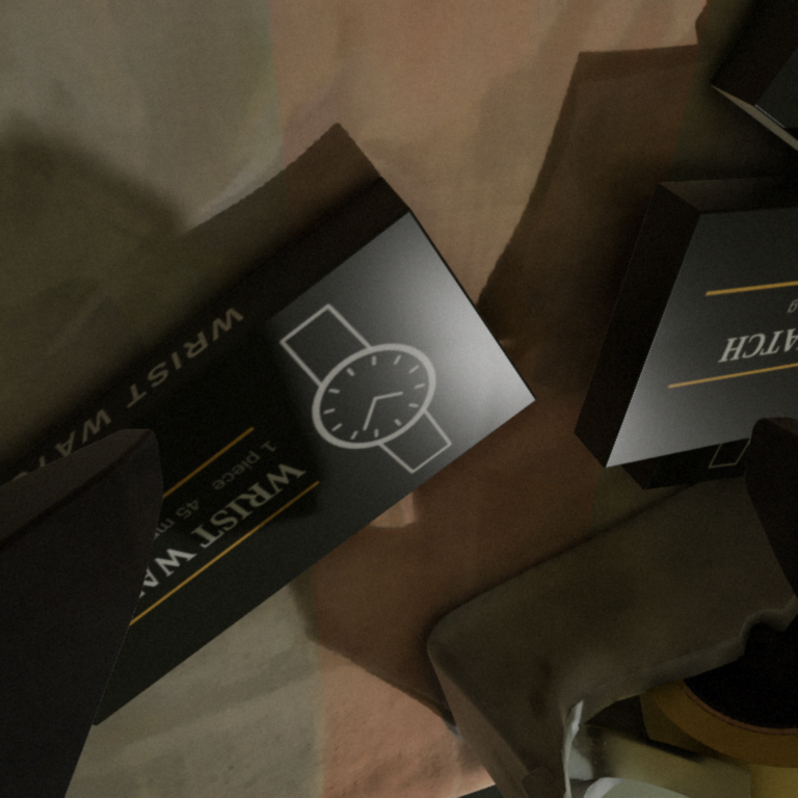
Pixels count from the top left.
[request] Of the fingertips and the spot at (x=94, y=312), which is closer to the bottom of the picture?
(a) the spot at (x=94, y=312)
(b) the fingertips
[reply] (b)
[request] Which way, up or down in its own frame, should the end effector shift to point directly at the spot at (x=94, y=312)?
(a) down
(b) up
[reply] (a)
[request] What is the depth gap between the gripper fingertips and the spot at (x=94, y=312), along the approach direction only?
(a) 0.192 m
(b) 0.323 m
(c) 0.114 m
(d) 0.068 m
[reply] (c)
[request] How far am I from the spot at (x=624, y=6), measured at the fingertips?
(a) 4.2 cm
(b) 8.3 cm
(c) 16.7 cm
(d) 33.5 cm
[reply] (c)
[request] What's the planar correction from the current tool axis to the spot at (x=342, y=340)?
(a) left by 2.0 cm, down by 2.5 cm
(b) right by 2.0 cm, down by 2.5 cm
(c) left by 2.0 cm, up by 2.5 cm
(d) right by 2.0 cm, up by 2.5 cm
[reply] (a)
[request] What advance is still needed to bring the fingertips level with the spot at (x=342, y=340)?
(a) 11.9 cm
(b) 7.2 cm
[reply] (a)
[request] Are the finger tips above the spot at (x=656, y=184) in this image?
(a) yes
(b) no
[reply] (b)
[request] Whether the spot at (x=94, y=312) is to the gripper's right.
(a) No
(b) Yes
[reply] (a)
